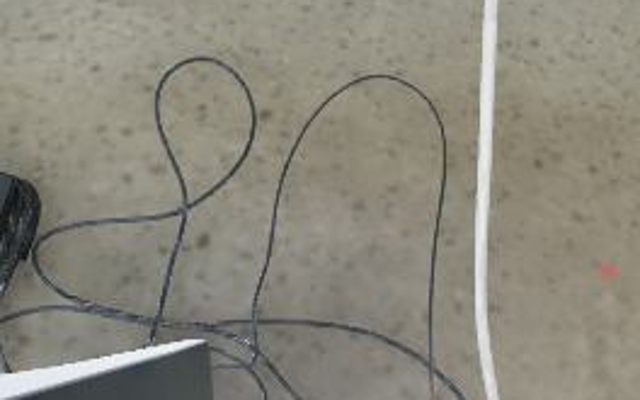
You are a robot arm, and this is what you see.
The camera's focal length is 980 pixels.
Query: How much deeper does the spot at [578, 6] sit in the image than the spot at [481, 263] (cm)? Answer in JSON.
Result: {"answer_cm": 46.1}
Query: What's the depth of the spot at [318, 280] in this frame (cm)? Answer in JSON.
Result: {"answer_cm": 80.0}
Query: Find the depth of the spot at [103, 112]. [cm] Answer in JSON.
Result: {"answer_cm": 88.7}
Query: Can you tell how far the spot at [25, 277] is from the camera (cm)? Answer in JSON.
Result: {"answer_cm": 79.2}
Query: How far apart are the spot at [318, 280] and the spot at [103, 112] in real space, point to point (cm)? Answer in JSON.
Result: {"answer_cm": 24.9}
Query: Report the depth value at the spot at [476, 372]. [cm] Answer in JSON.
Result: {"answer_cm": 75.9}
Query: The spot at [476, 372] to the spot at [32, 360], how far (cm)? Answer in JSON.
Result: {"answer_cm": 32.7}
